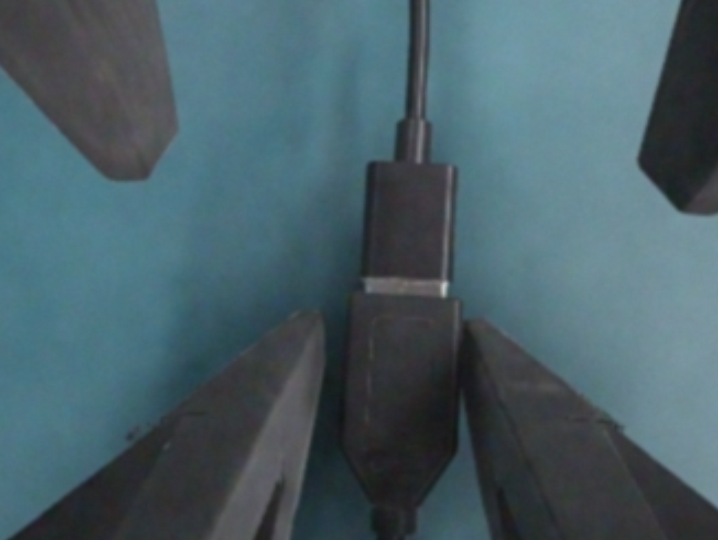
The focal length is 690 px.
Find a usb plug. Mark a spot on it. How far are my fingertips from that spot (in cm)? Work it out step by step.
Where the fingertips would meet: pixel (401, 350), depth ≈ 10.2 cm
Usb plug: pixel (419, 192), depth ≈ 10.3 cm
Forward = object depth − fingertip depth = 10.3 − 10.2 = 0.1 cm
Right of the fingertips ≈ 0.3 cm
Down from the fingertips ≈ -2.3 cm
Distance = √(forward² + right² + down²) = √(0.1² + 0.3² + (-2.3)²) = 2.3 cm
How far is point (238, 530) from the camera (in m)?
0.067
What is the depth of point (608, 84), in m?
0.131
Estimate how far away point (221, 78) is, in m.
0.128
